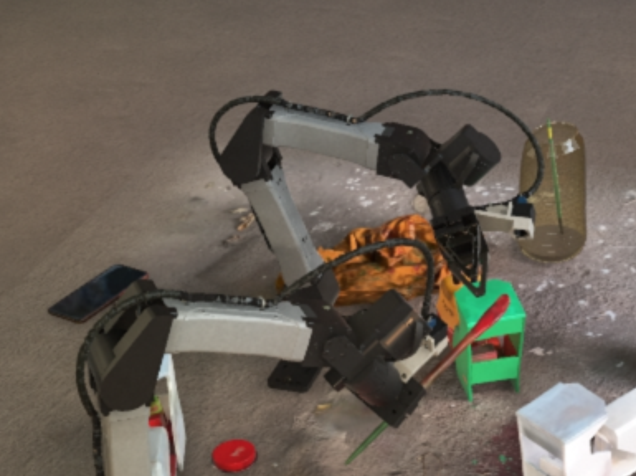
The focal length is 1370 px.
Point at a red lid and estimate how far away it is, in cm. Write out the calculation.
Position in the image: (233, 456)
Opposite edges: (211, 456), (257, 456)
Apparent size = 257 - 211 = 46 px
Real size ≈ 6.7 cm
Distance from the camera = focal length · real size / apparent size = 1370 · 6.7 / 46 = 199.5 cm
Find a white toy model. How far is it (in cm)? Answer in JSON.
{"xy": [618, 452], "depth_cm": 190.0}
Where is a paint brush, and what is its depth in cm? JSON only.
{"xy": [499, 306], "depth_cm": 188.5}
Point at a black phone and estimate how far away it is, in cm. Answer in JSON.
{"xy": [83, 304], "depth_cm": 242.4}
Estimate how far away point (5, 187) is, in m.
2.902
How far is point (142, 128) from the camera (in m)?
3.139
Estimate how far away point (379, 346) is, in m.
1.667
